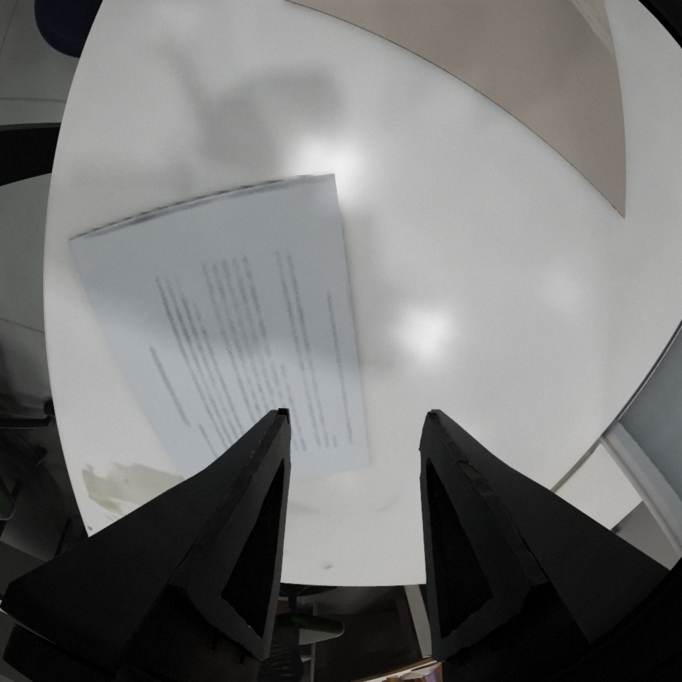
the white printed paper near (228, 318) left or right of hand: left
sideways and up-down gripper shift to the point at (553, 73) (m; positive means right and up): [0.108, 0.129]
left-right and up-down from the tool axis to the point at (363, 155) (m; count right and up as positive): [0.004, 0.068]
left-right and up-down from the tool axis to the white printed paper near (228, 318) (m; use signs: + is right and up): [-0.068, -0.013]
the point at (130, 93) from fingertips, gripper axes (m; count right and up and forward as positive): [-0.107, 0.111, 0.088]
